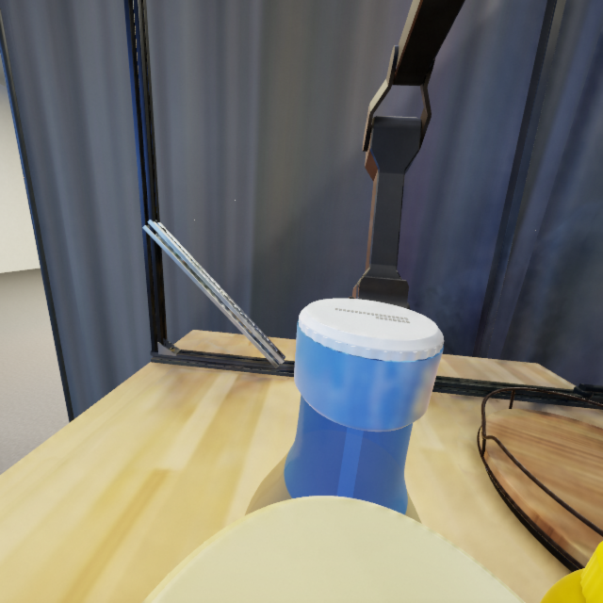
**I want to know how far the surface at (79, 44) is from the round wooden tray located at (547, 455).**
144.8 cm

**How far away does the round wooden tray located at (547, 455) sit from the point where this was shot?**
26.8 cm

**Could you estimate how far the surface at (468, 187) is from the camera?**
75.9 cm

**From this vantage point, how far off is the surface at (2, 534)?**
18.9 cm

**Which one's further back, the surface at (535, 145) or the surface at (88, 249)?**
the surface at (88, 249)

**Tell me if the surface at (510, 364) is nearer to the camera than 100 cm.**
yep

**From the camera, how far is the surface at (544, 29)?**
62.0 cm

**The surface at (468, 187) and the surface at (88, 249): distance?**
132.3 cm

